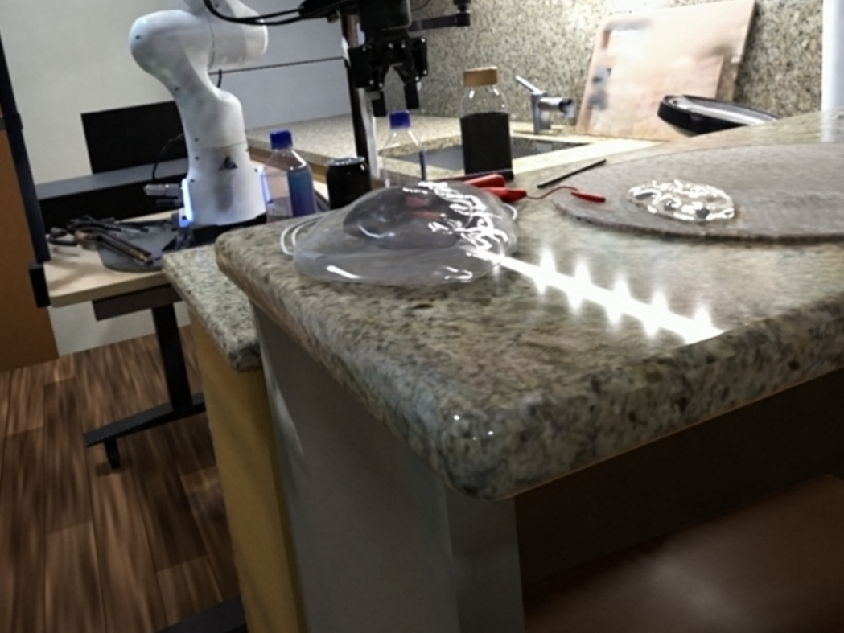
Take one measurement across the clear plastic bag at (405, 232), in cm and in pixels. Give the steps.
True span ≈ 17.0 cm
Edge pixels: (301, 238), (517, 227)
Apparent span = √((517 - 301)² + (238 - 227)²) = 216 px
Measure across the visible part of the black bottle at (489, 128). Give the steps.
True span ≈ 7.1 cm
Edge pixels: (460, 131), (510, 126)
Apparent span = √((510 - 460)² + (131 - 126)²) = 50 px
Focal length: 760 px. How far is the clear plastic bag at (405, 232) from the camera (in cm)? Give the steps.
Distance = focal length · true span / apparent span = 760 · 17.0 / 216 = 59.8 cm
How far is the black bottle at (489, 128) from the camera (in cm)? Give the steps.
Distance = focal length · true span / apparent span = 760 · 7.1 / 50 = 107.9 cm
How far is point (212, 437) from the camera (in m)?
1.26
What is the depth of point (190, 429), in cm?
263.9
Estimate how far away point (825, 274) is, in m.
0.45
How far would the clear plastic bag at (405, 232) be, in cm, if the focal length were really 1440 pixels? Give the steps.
Distance = focal length · true span / apparent span = 1440 · 17.0 / 216 = 113.3 cm
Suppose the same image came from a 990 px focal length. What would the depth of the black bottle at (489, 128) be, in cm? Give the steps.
Distance = focal length · true span / apparent span = 990 · 7.1 / 50 = 140.6 cm
